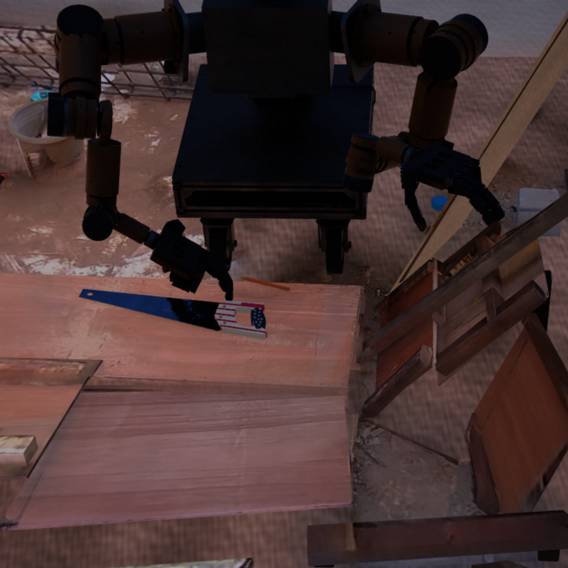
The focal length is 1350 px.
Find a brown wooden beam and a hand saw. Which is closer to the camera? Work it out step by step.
Brown wooden beam: pixel (469, 533), depth: about 315.6 cm
Hand saw: pixel (166, 308), depth: about 369.1 cm
Compare the depths: 315.6 < 369.1
Answer: brown wooden beam
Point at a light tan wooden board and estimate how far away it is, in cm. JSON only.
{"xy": [495, 149], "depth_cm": 353.1}
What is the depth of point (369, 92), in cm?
399.8
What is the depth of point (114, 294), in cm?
374.5
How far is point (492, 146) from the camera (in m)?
3.431
